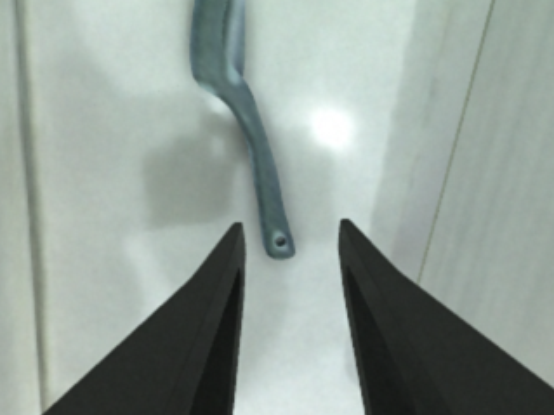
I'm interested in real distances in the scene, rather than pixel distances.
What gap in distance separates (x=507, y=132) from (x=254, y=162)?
5.35 inches

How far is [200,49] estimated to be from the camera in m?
0.153

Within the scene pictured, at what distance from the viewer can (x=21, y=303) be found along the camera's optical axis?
0.180 m

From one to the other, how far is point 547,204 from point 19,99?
0.253 metres

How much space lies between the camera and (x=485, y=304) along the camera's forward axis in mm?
180

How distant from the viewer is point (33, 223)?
18.4cm

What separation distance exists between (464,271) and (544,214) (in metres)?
0.062

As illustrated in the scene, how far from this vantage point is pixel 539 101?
0.143m

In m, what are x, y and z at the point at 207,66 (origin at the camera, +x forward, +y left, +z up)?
(0.157, 0.035, 0.075)

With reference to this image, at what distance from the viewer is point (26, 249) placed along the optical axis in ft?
0.596

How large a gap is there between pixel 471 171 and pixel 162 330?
0.626 feet

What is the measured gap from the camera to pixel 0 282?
154mm

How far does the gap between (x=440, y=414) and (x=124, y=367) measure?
48 millimetres

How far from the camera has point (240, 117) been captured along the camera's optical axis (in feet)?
0.558

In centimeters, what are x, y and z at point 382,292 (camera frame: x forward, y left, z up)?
(7.1, -2.3, -1.7)

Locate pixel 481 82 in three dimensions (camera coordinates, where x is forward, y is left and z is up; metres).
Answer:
(0.178, -0.122, 0.076)

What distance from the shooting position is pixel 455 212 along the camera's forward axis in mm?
202
